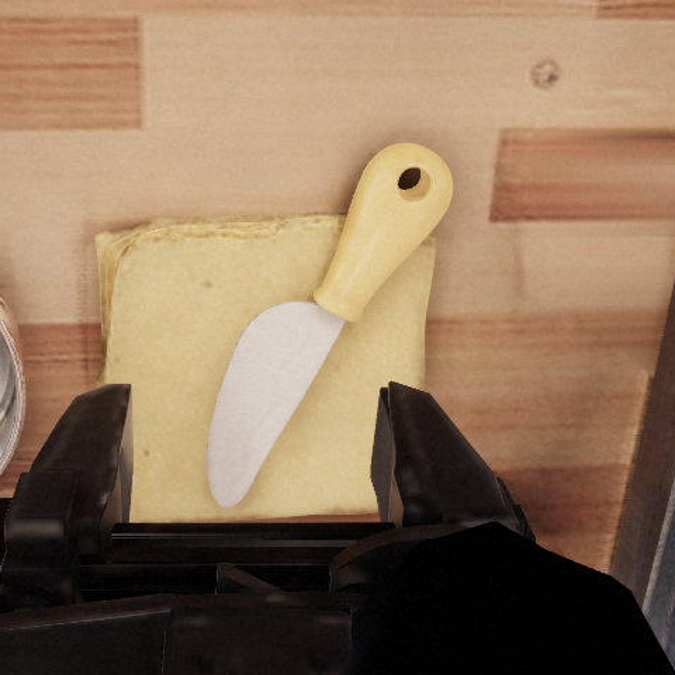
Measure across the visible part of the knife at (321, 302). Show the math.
Physical size ≈ 12.3 cm
Edges: (206, 465), (430, 150)
Size in pixels = √((430 - 206)² + (465 - 150)²) = 387 px
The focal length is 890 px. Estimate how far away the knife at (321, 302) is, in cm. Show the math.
Depth = focal length × physical size / size in pixels = 890 × 12.3 / 387 = 28.3 cm
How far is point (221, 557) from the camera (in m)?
0.15
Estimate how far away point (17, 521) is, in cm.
14.5
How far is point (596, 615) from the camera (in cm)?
1.7
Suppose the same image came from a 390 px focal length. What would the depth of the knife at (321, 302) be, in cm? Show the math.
Depth = focal length × physical size / size in pixels = 390 × 12.3 / 387 = 12.4 cm
